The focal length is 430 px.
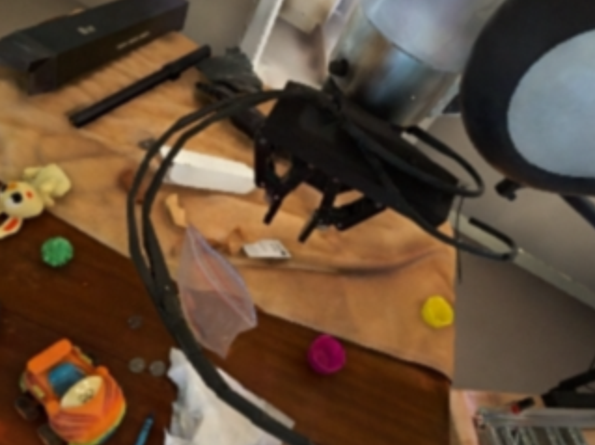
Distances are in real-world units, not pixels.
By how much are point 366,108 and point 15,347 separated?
1.657 feet

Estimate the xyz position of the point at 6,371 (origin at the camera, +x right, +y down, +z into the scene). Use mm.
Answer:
(-348, 181, 496)

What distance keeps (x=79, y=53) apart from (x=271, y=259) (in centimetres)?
51.4

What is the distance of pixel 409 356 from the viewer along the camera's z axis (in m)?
0.764

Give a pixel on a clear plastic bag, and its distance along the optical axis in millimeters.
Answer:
(219,302), 537 millimeters

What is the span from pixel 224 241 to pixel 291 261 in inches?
5.24

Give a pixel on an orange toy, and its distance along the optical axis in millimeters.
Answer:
(62,367), 473 millimeters

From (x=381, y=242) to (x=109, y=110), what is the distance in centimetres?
58.5

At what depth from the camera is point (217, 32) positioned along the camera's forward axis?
2.147 m

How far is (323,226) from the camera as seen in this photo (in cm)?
44.2

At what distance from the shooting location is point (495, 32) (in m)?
0.197

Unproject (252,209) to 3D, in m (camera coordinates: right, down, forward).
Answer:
(-0.082, -0.018, 0.796)

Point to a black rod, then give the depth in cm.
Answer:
[109,105], 81.6 cm

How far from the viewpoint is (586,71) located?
171 mm

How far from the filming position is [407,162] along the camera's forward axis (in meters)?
0.281

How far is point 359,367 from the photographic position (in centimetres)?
71.0

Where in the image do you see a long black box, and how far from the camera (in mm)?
(107, 32), 860 mm

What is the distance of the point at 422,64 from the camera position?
284 millimetres

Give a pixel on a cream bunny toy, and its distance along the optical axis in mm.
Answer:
[49,177], 631 mm
